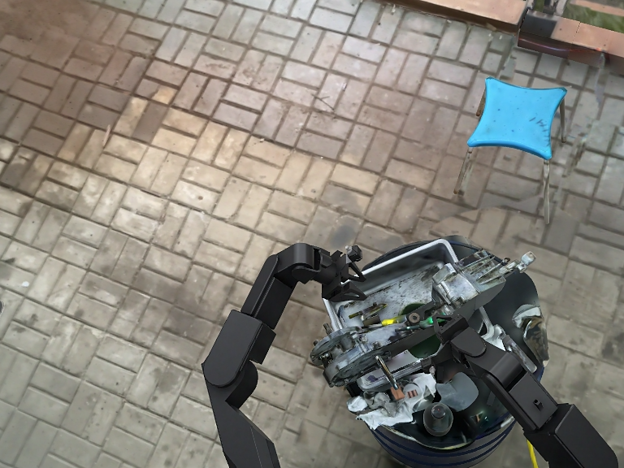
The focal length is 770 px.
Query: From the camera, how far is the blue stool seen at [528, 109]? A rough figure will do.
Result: Approximately 2.8 m
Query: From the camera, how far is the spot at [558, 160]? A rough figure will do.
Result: Approximately 3.1 m
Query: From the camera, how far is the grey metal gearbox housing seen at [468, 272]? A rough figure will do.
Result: Approximately 1.8 m
